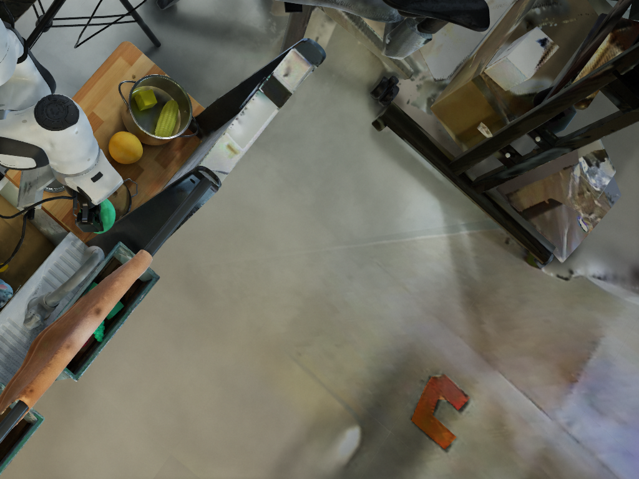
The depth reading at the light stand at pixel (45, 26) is 407 centimetres.
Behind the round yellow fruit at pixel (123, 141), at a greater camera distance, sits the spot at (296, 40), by 85 centimetres.
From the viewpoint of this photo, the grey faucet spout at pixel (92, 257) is 324 centimetres away.
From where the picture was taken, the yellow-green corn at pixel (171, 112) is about 360 centimetres away.
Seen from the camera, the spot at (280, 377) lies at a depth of 424 centimetres.
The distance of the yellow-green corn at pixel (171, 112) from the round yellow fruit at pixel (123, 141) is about 14 centimetres.
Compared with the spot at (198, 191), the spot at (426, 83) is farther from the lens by 161 centimetres.
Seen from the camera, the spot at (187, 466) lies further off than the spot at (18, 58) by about 115 centimetres.
